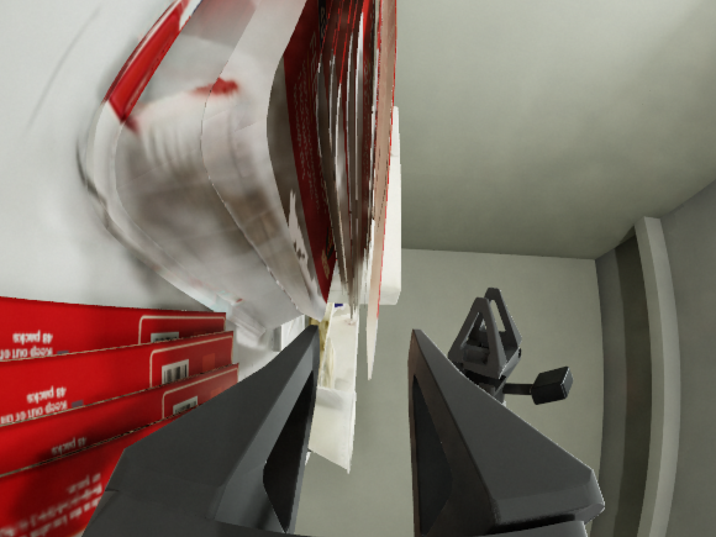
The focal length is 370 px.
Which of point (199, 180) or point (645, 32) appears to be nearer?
point (199, 180)

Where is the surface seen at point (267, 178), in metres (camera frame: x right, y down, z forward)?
(-0.032, -0.031, 0.122)

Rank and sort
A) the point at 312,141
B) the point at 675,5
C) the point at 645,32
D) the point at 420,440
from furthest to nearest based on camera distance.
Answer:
the point at 645,32
the point at 675,5
the point at 312,141
the point at 420,440

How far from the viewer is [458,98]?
62.18 inches

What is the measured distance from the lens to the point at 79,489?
0.208ft

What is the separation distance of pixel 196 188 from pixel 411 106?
1774mm

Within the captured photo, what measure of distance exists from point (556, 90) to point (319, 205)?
1.73 meters

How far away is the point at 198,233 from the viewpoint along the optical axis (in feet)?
0.43

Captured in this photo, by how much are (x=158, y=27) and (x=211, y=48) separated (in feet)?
0.09

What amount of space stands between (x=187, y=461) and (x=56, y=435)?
2.11 inches

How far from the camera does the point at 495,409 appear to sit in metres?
0.06

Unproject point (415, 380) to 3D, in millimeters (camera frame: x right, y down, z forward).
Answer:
(17, 33, 105)

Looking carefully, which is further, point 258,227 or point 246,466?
point 258,227

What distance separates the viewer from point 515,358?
40.6 cm

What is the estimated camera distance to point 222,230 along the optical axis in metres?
0.14

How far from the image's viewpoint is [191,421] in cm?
5.5

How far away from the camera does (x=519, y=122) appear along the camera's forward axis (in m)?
1.69
